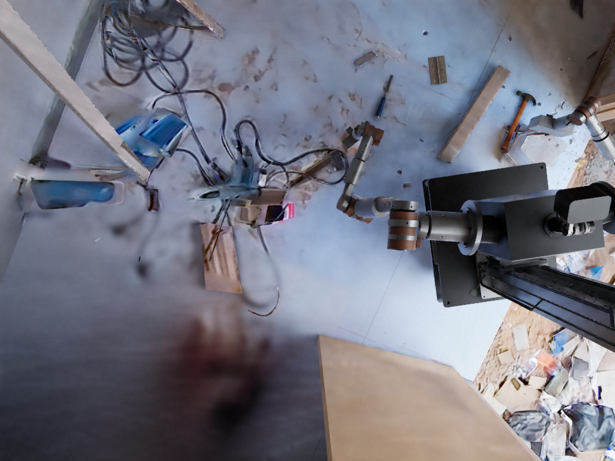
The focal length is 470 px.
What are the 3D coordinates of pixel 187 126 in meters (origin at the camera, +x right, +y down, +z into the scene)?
(-0.538, -0.463, 2.106)

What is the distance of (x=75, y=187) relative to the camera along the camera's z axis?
209.4cm

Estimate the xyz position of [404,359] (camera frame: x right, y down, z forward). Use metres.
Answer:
(0.455, 0.608, 2.212)

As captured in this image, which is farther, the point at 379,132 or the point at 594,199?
the point at 379,132

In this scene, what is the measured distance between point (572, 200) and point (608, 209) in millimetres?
105

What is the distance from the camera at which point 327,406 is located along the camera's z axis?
1496 mm

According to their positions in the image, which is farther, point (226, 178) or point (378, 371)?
point (226, 178)

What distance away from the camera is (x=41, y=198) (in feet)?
6.880

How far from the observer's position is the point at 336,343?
220.6 cm

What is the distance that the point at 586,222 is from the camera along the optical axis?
127.1 cm

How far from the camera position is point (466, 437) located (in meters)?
1.527

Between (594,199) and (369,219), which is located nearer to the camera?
(594,199)

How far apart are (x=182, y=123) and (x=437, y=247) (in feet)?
3.966

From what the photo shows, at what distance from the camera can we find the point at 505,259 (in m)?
1.441

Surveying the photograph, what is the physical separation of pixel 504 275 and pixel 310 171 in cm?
96.9

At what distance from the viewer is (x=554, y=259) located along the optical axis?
1.880m

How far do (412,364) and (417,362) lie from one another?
0.192 feet
